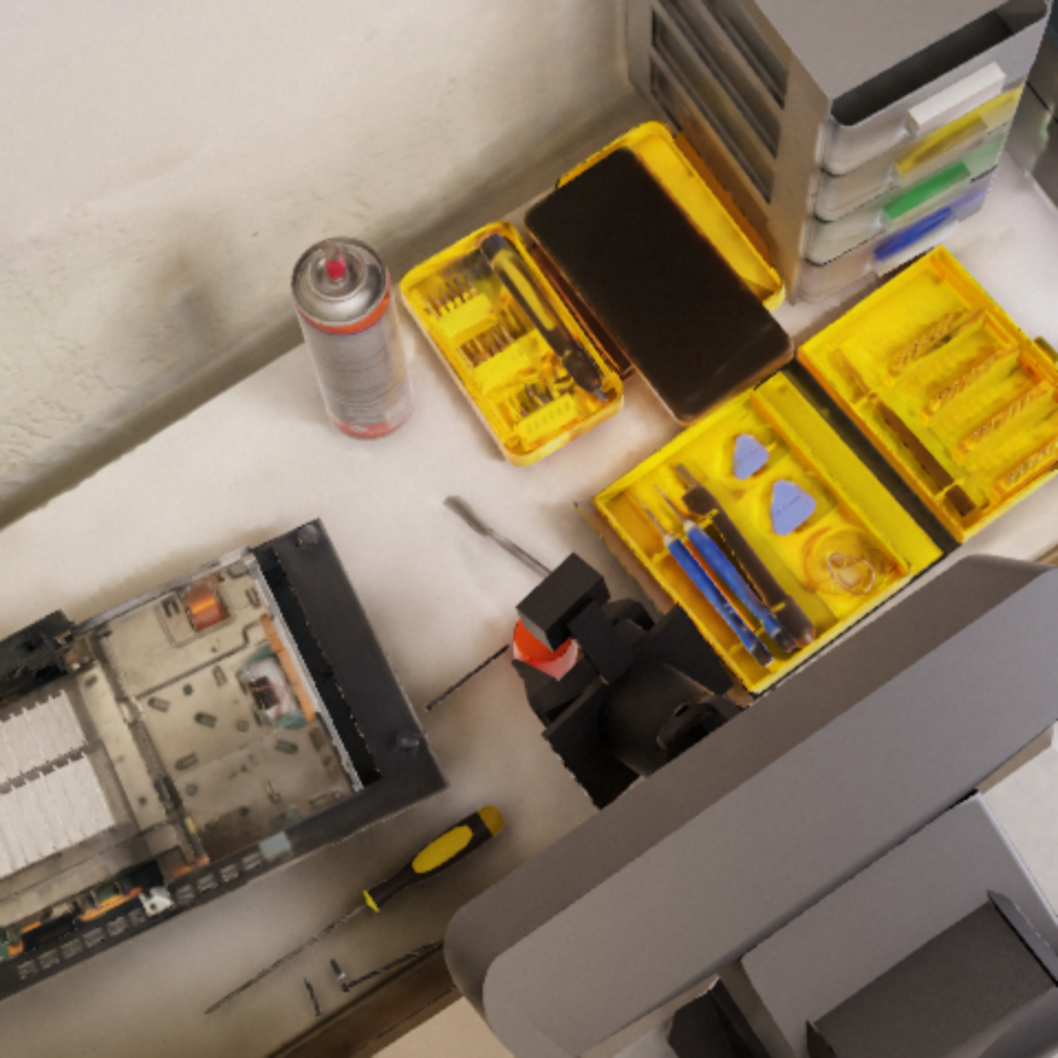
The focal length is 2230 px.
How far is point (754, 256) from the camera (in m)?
1.34
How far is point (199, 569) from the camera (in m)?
1.27
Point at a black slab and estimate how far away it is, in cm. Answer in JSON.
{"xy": [600, 221], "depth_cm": 133.6}
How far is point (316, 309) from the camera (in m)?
1.19
